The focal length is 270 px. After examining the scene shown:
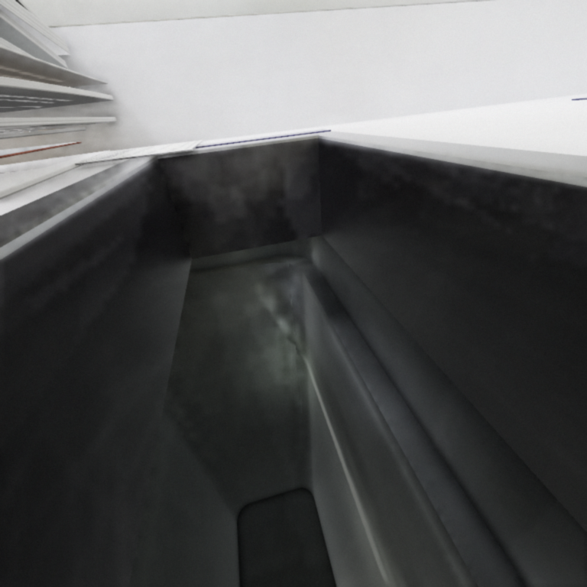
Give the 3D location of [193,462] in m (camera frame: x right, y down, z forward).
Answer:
(-0.166, 0.281, 0.452)

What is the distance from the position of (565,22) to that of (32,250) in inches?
22.88

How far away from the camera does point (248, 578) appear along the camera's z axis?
0.538 m

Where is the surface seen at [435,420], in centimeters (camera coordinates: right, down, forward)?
(7.4, 6.6, 14.1)

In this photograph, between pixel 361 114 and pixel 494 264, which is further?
pixel 361 114

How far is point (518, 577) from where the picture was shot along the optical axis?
0.346 feet

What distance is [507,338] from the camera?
87 mm

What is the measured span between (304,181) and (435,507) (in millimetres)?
233

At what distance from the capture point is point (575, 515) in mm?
77

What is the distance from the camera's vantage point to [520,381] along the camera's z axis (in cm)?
8.6

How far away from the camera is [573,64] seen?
14.35 inches

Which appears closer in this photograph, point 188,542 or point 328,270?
point 328,270

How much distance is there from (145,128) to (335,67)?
223mm

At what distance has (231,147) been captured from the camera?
211 mm

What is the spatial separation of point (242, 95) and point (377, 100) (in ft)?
0.537

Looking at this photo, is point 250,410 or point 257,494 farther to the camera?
point 257,494

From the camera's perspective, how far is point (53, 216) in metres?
0.077

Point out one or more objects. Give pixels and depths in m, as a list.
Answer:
- reddish-brown folder [5, 155]: 0.165 m
- magazine [43, 96]: 0.177 m
